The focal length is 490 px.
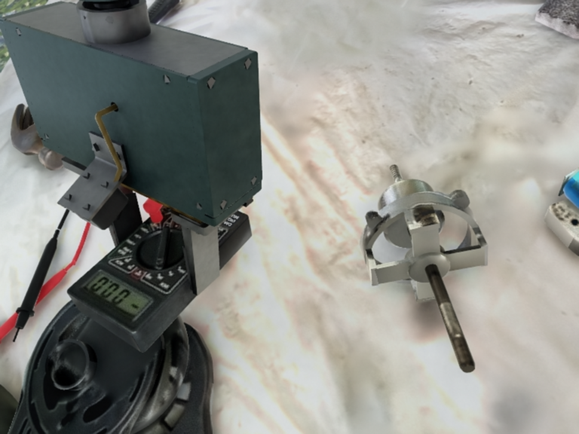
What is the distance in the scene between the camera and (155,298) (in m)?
0.32

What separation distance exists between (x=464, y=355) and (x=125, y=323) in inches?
8.01

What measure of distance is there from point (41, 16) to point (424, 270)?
0.907 feet

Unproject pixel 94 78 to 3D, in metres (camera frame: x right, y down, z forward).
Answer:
(-0.100, -0.071, 0.252)

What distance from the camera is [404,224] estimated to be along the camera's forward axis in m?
0.35

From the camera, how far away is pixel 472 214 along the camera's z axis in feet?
1.07

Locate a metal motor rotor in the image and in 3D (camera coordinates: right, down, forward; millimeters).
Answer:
(408, 200), at (77, -11, 317)

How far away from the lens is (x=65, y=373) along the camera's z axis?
372mm

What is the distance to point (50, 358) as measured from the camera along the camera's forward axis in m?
0.37

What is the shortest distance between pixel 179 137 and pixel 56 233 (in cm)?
30.1

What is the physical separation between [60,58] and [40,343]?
23.9cm

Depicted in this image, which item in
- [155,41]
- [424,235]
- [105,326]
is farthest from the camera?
[105,326]

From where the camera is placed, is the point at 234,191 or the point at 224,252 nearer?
the point at 234,191

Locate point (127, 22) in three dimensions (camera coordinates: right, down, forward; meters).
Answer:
(-0.080, -0.095, 0.240)

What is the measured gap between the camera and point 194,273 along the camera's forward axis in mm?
321

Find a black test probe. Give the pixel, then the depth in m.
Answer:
(43, 266), 0.452 m

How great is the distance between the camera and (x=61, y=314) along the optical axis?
1.299 ft

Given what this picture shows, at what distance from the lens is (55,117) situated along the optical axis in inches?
11.67

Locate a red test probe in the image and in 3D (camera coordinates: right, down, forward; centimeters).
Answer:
[44,291], at (-22.3, 6.8, 44.6)

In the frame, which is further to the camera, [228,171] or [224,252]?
[224,252]
